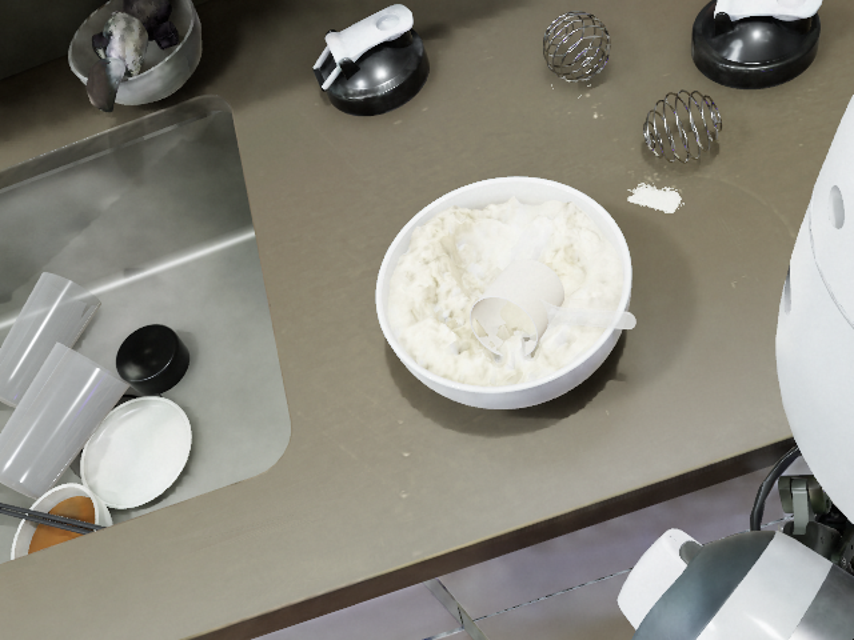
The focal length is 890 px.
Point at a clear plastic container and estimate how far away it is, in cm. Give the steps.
Location: (55, 443)
Edges: (15, 490), (94, 361)
Size in pixels = sqrt((94 - 15)^2 + (490 - 361)^2) = 151 px
True size ≈ 13.6 cm
Depth = focal length * true size / size in pixels = 890 * 13.6 / 151 = 80.2 cm
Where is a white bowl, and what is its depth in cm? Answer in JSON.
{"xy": [599, 352], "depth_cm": 53.6}
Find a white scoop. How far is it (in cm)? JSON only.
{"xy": [525, 292], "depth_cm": 54.5}
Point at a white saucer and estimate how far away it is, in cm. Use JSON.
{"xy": [152, 450], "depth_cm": 87.1}
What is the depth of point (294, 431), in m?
0.629
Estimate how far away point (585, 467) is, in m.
0.567
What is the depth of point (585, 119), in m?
0.713
